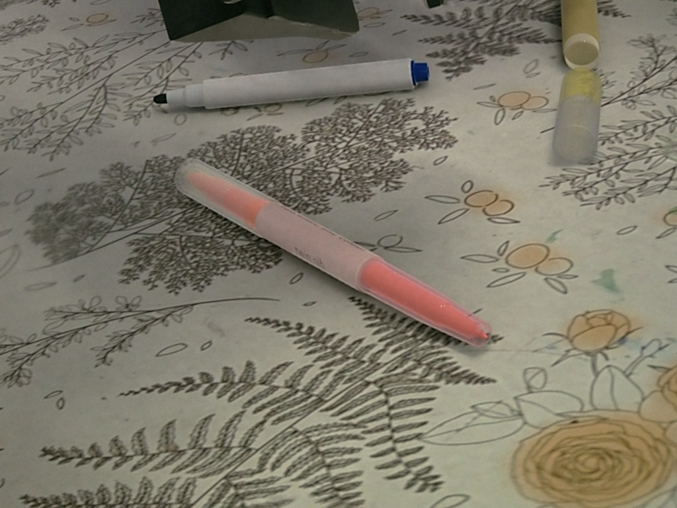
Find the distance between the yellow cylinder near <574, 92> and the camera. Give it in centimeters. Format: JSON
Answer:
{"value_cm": 69.1}
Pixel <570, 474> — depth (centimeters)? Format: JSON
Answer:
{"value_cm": 55.1}
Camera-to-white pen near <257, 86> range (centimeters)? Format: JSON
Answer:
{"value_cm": 74.1}
